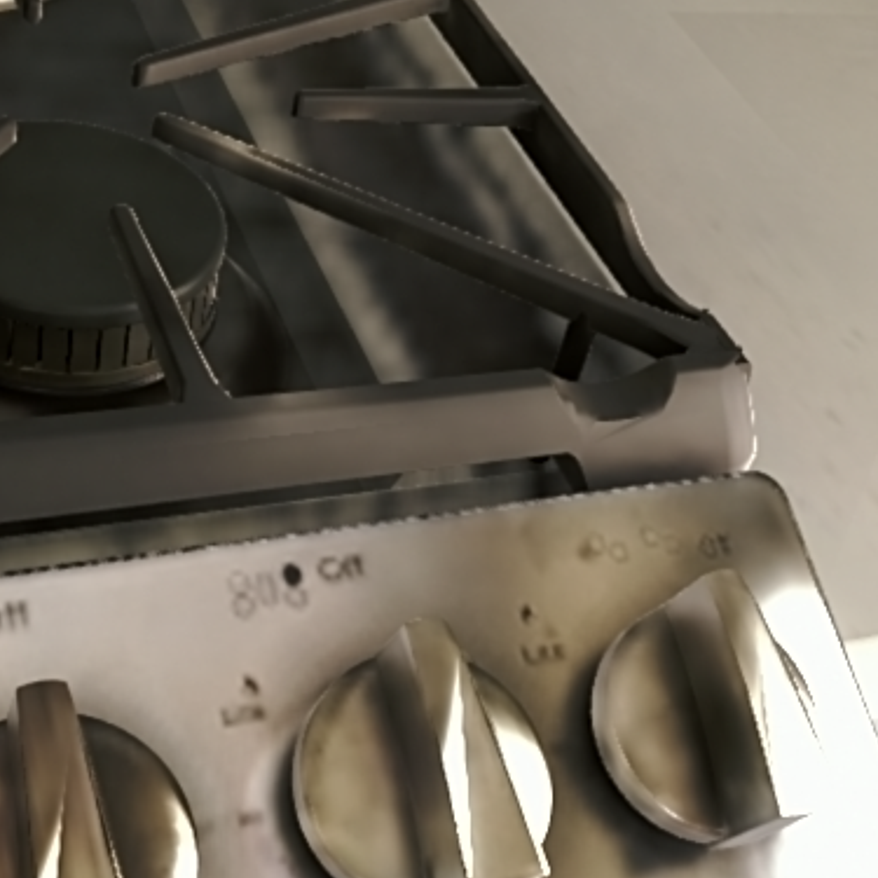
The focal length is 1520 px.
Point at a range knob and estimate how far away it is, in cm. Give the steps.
Position in the image: (413, 799)
Edges: (325, 869), (526, 709)
Apparent span = sqrt((526 - 325)^2 + (869 - 709)^2) = 257 px
Physical span: about 5.1 cm
Depth = focal length * physical span / apparent span = 1520 * 5.1 / 257 = 30.2 cm
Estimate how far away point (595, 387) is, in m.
0.367
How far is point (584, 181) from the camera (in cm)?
43.0
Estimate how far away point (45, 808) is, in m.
0.246
